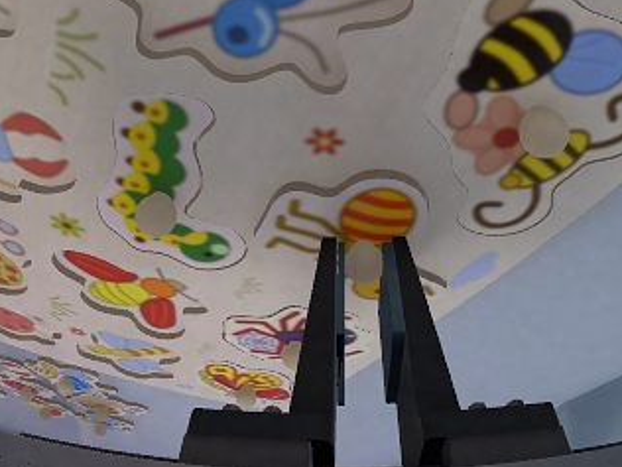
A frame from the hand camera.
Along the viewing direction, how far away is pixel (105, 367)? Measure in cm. 25.8 cm.
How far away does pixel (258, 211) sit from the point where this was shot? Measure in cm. 13.8 cm.
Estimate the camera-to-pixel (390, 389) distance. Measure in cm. 11.8 cm.
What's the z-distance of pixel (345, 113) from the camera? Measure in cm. 10.8 cm.
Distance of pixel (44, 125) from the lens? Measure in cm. 11.7 cm.
